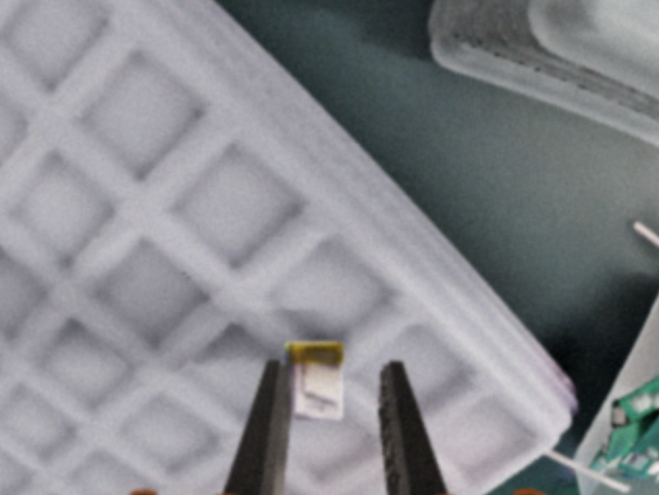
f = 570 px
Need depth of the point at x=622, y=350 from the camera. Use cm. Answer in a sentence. The camera's distance to the point at x=622, y=350 comes out to 26.2 cm.
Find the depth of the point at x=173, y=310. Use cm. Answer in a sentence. In this image, the depth of the point at x=173, y=310 is roughly 20.7 cm.
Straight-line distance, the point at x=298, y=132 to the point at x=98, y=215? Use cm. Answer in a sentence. Measured point to point, the point at x=298, y=132 and the point at x=98, y=215 are 7.8 cm apart.
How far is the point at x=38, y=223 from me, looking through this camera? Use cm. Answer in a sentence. The camera sees the point at x=38, y=223 at a depth of 19.5 cm.
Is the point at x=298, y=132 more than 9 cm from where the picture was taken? yep
